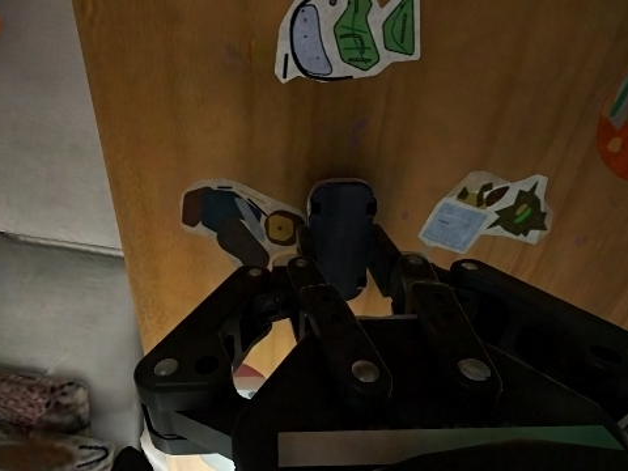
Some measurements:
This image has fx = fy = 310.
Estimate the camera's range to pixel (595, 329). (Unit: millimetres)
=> 95
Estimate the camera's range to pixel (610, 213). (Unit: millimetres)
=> 197
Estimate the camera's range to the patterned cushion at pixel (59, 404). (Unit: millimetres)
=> 828
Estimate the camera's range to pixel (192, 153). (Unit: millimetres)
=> 150
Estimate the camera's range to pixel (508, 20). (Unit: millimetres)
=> 145
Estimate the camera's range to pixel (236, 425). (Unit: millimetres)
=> 66
